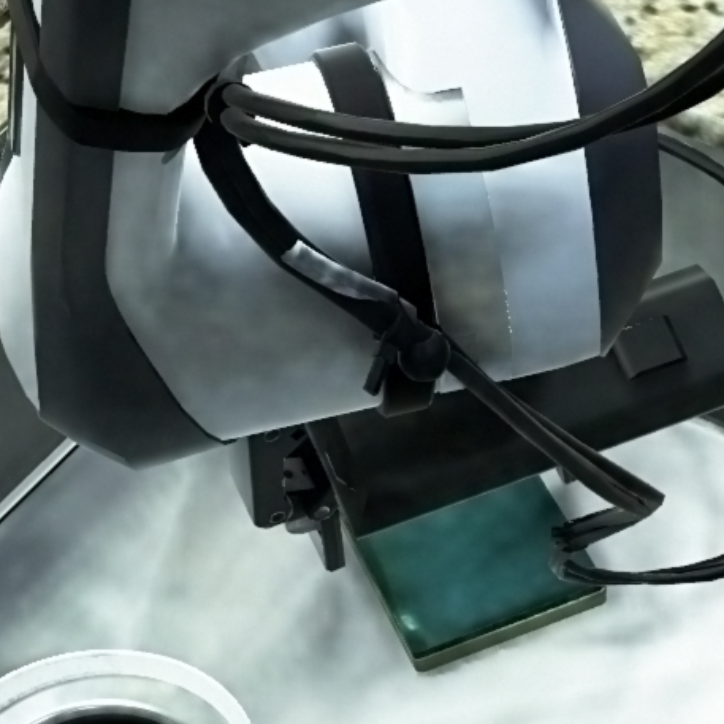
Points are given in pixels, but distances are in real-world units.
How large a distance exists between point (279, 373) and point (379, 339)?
0.103 feet

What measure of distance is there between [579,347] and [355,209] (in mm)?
77

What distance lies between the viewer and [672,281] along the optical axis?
0.901m

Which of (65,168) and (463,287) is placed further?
(463,287)

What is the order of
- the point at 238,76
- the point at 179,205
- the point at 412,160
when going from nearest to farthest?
the point at 412,160
the point at 238,76
the point at 179,205

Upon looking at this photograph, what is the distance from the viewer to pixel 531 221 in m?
0.753

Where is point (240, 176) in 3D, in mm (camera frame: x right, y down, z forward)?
(-29, -45, 702)

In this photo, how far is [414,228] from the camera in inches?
29.45

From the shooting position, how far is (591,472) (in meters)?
0.807

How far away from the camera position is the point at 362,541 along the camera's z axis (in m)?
1.059

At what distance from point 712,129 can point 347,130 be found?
41.4 centimetres

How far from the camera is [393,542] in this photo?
1.056 meters

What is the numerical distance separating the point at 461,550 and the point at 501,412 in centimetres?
28.5

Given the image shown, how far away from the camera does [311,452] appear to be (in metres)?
1.012

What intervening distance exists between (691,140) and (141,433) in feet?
1.008

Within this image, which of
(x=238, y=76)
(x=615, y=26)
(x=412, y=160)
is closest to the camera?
(x=412, y=160)

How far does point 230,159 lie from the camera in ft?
2.286

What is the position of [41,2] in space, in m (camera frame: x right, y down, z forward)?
(-0.070, -0.079, 0.639)

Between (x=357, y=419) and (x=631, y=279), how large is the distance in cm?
13.0

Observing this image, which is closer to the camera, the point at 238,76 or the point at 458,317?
the point at 238,76

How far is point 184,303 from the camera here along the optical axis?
74.3 cm

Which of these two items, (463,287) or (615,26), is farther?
(615,26)

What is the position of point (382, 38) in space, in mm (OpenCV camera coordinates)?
(5, -86, 769)
